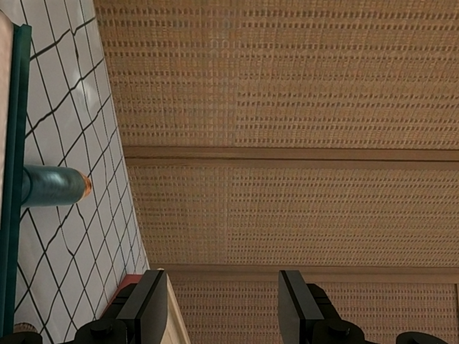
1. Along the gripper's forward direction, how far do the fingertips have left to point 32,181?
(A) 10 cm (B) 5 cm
A
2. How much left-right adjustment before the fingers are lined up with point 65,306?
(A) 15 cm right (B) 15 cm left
B
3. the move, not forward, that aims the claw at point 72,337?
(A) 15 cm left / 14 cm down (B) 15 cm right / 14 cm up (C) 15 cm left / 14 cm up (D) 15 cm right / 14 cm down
A
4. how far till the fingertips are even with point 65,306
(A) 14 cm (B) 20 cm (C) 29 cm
B
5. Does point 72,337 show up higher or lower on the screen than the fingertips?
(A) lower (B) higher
A
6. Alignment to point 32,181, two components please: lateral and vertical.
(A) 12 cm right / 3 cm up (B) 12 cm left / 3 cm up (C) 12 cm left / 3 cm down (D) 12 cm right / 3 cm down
B
